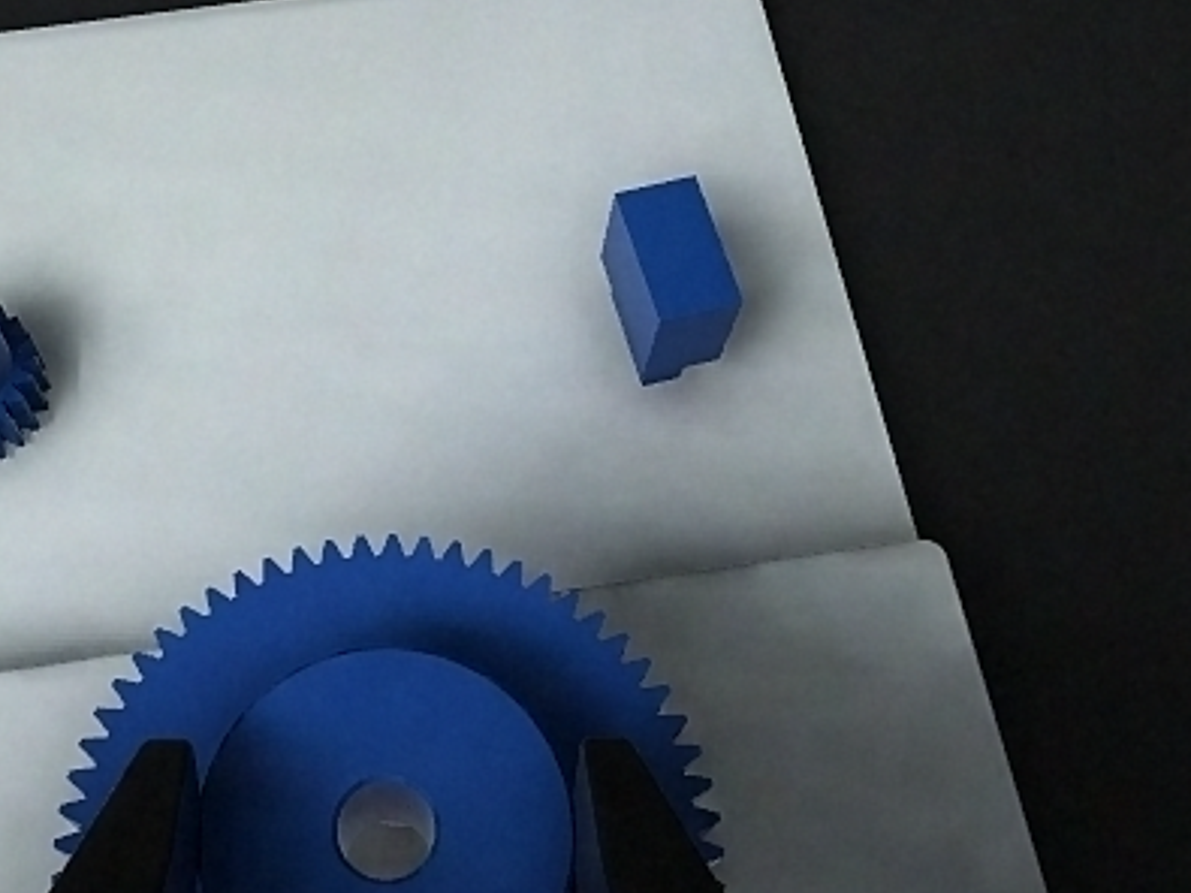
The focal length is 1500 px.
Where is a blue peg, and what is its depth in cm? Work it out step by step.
Location: (655, 309)
Endpoints: (640, 187), (699, 364)
Apparent size = √((699 − 640)² + (364 − 187)²) = 187 px
Actual size ≈ 2.6 cm
Distance from the camera = focal length × actual size / apparent size = 1500 × 2.6 / 187 = 20.9 cm
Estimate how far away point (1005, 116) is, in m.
0.25
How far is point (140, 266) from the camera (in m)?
0.23
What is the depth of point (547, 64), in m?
0.24
